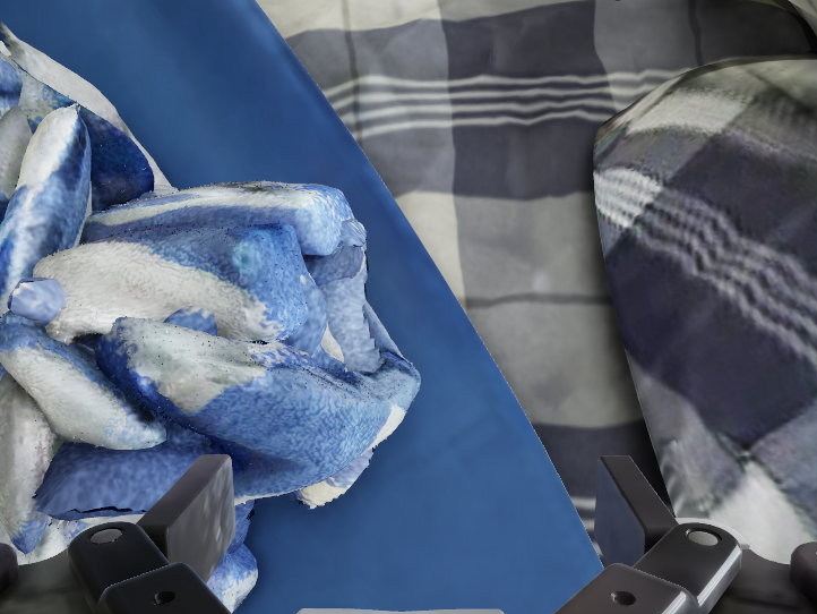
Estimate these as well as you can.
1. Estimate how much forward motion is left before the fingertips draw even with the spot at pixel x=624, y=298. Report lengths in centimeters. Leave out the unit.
25.1
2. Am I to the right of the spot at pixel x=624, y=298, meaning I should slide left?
no
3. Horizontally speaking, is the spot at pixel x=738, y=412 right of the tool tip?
yes
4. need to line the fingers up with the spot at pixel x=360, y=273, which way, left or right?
left
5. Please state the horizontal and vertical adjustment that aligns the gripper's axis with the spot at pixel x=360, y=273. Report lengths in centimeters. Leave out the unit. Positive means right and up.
-3.5, 2.7
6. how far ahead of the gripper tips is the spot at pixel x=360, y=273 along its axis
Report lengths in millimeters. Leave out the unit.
191
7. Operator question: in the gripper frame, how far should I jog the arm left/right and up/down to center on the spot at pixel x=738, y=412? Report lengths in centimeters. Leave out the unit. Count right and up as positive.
17.4, -5.1
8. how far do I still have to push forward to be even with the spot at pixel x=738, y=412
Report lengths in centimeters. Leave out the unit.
19.4
